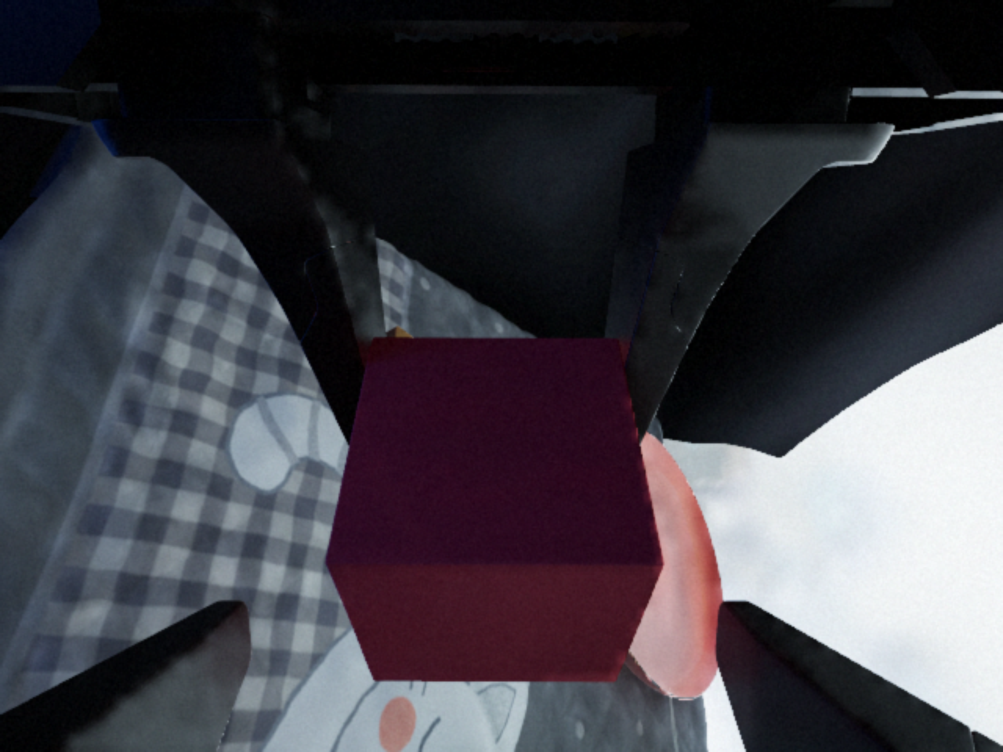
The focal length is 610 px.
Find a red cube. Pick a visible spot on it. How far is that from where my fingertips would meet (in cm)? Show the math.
Where the fingertips would meet: at (484, 632), depth ≈ 9.4 cm
Red cube: at (441, 574), depth ≈ 9.1 cm
Ahead = object depth − fingertip depth = 9.1 − 9.4 = -0.3 cm
Right of the fingertips ≈ -0.6 cm
Down from the fingertips ≈ -1.0 cm
Distance = √(ahead² + right² + down²) = √((-0.3)² + (-0.6)² + (-1.0)²) = 1.2 cm
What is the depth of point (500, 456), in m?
0.10
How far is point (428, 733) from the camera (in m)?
0.27
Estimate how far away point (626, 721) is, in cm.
38.8
